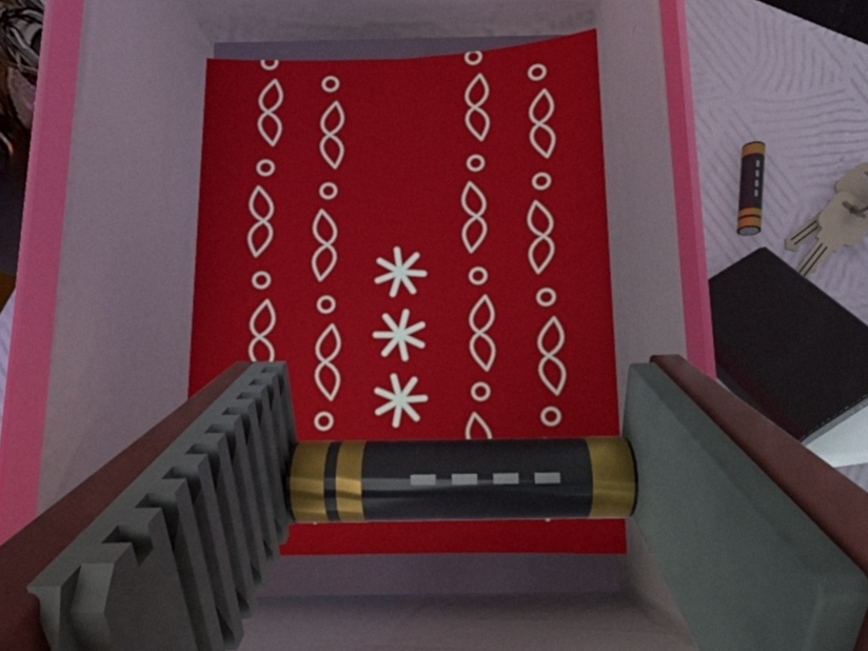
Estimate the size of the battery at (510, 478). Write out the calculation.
True size ≈ 4.2 cm
Opposite edges: (286, 482), (638, 476)
Apparent size = √((638 - 286)² + (482 - 476)²) = 352 px
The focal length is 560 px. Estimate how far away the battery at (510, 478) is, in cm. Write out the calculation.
Distance = focal length · true size / apparent size = 560 · 4.2 / 352 = 6.7 cm
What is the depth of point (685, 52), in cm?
16.5
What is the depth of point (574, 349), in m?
0.247
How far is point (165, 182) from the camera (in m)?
0.235
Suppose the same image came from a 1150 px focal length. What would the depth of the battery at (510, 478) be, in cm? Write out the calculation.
Distance = focal length · true size / apparent size = 1150 · 4.2 / 352 = 13.7 cm
